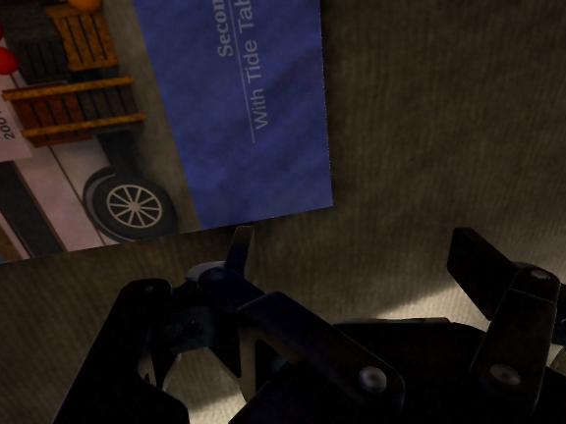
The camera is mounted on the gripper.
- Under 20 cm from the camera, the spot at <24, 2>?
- yes
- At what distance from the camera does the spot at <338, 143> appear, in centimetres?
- Relative to the camera, the spot at <338, 143> sits at a depth of 14.0 cm.
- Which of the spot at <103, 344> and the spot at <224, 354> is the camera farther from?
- Seen from the camera, of the spot at <103, 344> and the spot at <224, 354> the further one is the spot at <224, 354>.
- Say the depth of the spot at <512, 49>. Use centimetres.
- The z-distance from the camera to the spot at <512, 49> is 12.8 cm.
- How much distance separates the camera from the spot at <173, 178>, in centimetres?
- The camera sees the spot at <173, 178> at a depth of 12.7 cm.
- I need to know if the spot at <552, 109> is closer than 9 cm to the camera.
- no
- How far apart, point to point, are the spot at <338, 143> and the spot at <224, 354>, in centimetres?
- The vector from the spot at <338, 143> to the spot at <224, 354> has a length of 8.6 cm.
